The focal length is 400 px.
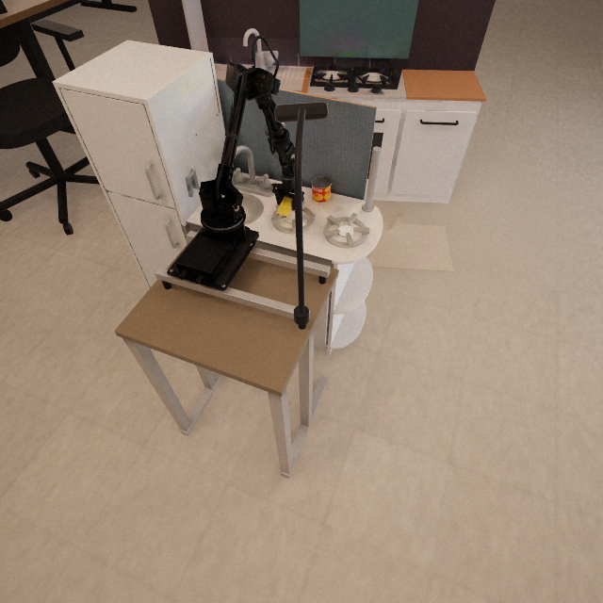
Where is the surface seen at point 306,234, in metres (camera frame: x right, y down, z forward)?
(0.015, -0.202, 1.205)

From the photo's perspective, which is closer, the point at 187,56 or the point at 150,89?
the point at 150,89

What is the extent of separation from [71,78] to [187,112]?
0.293m

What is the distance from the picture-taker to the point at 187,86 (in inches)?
42.40

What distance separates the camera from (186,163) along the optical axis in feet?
3.824

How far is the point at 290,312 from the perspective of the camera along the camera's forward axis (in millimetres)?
842

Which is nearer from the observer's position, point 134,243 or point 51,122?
point 134,243

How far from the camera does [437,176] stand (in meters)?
1.961

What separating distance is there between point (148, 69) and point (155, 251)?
1.876ft

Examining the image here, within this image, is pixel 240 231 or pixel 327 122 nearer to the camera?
pixel 240 231

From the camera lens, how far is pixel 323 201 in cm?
129.8

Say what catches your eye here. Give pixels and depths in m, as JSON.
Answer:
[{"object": "refrigerator door", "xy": [112, 152], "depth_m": 1.130}]

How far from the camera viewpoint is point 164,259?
143.8 cm

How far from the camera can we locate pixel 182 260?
0.872 metres

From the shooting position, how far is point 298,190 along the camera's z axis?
63.1cm

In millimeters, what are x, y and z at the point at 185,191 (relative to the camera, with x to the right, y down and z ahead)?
(-347, -327, 1201)

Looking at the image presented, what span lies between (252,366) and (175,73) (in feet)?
2.610

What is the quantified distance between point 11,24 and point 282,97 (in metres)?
1.555
